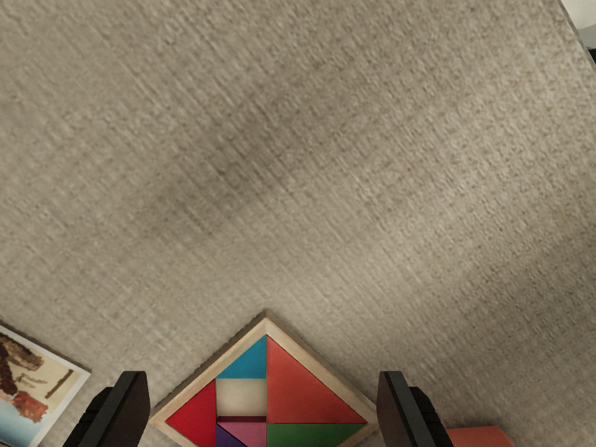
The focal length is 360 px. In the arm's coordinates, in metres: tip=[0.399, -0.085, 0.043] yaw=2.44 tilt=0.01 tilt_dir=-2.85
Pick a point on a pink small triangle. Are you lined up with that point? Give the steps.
Pink small triangle: pixel (254, 435)
Going straight down, the gripper lands at: (269, 271)
Gap right in the picture ~ -0.011 m
Gap up in the picture ~ -0.125 m
Picture right, in the arm's axes = (cos(yaw), sin(yaw)) = (cos(2.44), sin(2.44)) = (-0.764, 0.645)
Picture up, in the arm's axes = (-sin(yaw), cos(yaw)) = (-0.645, -0.764)
Move = gap right * picture right + gap up * picture up = -0.011 * (-0.764, 0.645) + (-0.125) * (-0.645, -0.764) = (0.089, 0.088) m
New position = tip + move = (0.399, -0.085) + (0.089, 0.088) = (0.488, 0.003) m
Distance to move = sqrt(0.089**2 + 0.088**2) = 0.125 m
Lined up (within 0.02 m)? 0.125 >= 0.02, so no
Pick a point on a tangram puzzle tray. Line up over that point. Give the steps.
Tangram puzzle tray: pixel (242, 393)
Going straight down, the gripper lands at: (269, 271)
Gap right in the picture ~ -0.020 m
Gap up in the picture ~ -0.094 m
Picture right, in the arm's axes = (cos(yaw), sin(yaw)) = (cos(2.44), sin(2.44)) = (-0.764, 0.645)
Picture up, in the arm's axes = (-sin(yaw), cos(yaw)) = (-0.645, -0.764)
Move = gap right * picture right + gap up * picture up = -0.020 * (-0.764, 0.645) + (-0.094) * (-0.645, -0.764) = (0.076, 0.059) m
New position = tip + move = (0.399, -0.085) + (0.076, 0.059) = (0.475, -0.026) m
Distance to move = sqrt(0.076**2 + 0.059**2) = 0.096 m
Lined up to begin with (within 0.02 m)? 0.096 >= 0.02, so no
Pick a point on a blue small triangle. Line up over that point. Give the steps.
Blue small triangle: pixel (257, 368)
Going straight down, the gripper lands at: (269, 271)
Gap right in the picture ~ -0.009 m
Gap up in the picture ~ -0.067 m
Picture right, in the arm's axes = (cos(yaw), sin(yaw)) = (cos(2.44), sin(2.44)) = (-0.764, 0.645)
Picture up, in the arm's axes = (-sin(yaw), cos(yaw)) = (-0.645, -0.764)
Move = gap right * picture right + gap up * picture up = -0.009 * (-0.764, 0.645) + (-0.067) * (-0.645, -0.764) = (0.050, 0.045) m
New position = tip + move = (0.399, -0.085) + (0.050, 0.045) = (0.449, -0.040) m
Distance to move = sqrt(0.050**2 + 0.045**2) = 0.067 m
Lined up to begin with (within 0.02 m)? 0.067 >= 0.02, so no
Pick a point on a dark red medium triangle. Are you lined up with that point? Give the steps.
Dark red medium triangle: pixel (201, 409)
Going straight down, the gripper lands at: (269, 271)
Gap right in the picture ~ -0.049 m
Gap up in the picture ~ -0.102 m
Picture right, in the arm's axes = (cos(yaw), sin(yaw)) = (cos(2.44), sin(2.44)) = (-0.764, 0.645)
Picture up, in the arm's axes = (-sin(yaw), cos(yaw)) = (-0.645, -0.764)
Move = gap right * picture right + gap up * picture up = -0.049 * (-0.764, 0.645) + (-0.102) * (-0.645, -0.764) = (0.103, 0.046) m
New position = tip + move = (0.399, -0.085) + (0.103, 0.046) = (0.502, -0.039) m
Distance to move = sqrt(0.103**2 + 0.046**2) = 0.113 m
Lined up (within 0.02 m)? 0.113 >= 0.02, so no
